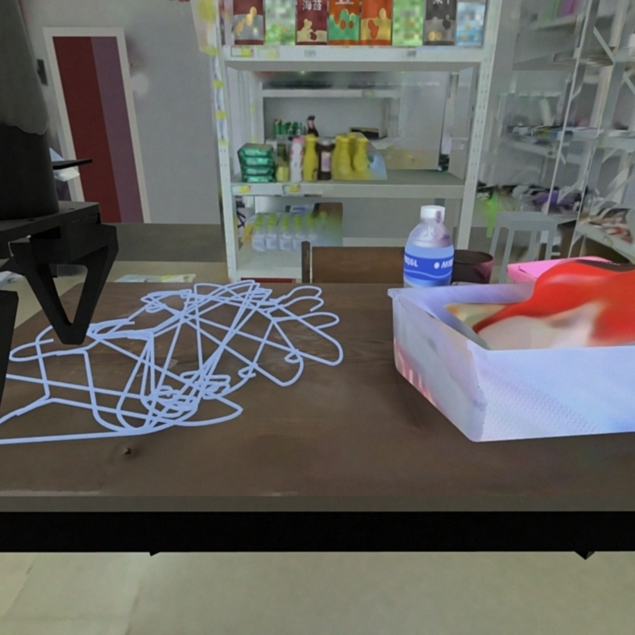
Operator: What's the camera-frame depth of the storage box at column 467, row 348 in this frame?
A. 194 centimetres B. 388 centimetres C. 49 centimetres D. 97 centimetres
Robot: C
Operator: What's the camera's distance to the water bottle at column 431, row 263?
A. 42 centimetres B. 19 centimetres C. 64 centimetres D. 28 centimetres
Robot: C
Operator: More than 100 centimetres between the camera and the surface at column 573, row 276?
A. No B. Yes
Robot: A
